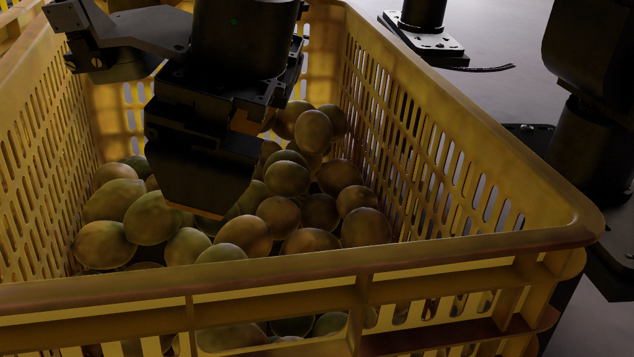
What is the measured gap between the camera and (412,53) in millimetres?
456

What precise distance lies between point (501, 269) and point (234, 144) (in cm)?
15.4

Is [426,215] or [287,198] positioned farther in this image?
[287,198]

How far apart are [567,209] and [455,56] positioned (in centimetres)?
43.9

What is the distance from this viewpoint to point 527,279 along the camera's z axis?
0.789 feet

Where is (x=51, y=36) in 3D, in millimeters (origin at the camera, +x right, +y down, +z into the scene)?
(-251, -134, 458)

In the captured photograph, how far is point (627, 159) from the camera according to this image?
337 millimetres

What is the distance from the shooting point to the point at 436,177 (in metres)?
0.40

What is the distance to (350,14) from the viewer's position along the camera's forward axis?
0.59m

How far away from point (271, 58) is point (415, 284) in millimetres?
142

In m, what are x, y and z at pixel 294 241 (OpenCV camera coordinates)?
(-0.023, 0.064, 0.494)

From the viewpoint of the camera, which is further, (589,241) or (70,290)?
(589,241)

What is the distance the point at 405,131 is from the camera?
456 millimetres

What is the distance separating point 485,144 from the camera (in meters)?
0.33

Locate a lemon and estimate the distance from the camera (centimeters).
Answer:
(145, 220), 45.6 centimeters

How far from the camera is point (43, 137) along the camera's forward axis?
0.41 metres

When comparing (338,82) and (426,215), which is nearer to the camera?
(426,215)

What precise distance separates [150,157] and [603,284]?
11.22 inches
